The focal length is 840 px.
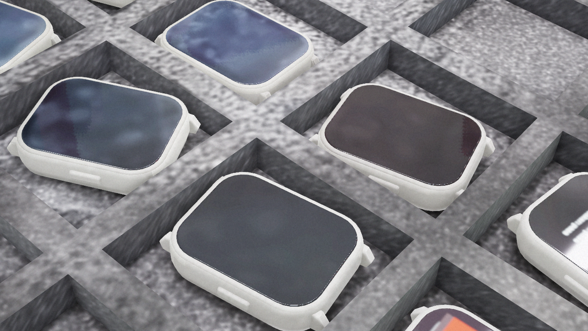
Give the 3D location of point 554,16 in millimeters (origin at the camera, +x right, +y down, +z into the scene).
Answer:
(100, -57, 323)

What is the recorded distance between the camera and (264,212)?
0.233 m

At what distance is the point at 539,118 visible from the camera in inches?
10.45

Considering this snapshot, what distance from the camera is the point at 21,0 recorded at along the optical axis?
31.3 centimetres

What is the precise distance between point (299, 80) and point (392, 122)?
0.113ft

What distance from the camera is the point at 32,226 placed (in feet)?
0.740

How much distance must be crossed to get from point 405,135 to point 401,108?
0.041 ft

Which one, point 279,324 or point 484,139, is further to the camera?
point 484,139

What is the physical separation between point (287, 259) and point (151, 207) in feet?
0.135

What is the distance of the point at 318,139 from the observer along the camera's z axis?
258 millimetres

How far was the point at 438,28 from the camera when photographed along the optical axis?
0.318m

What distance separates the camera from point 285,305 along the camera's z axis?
0.696 ft

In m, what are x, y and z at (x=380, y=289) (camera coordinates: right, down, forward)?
(0.022, 0.032, 0.216)

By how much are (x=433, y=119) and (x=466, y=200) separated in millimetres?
35

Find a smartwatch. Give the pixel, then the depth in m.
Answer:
(224, 242), 0.225 m

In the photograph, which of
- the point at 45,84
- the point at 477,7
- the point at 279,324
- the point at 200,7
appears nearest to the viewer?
the point at 279,324

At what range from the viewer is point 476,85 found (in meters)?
0.276

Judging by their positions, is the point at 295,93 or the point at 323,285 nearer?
the point at 323,285
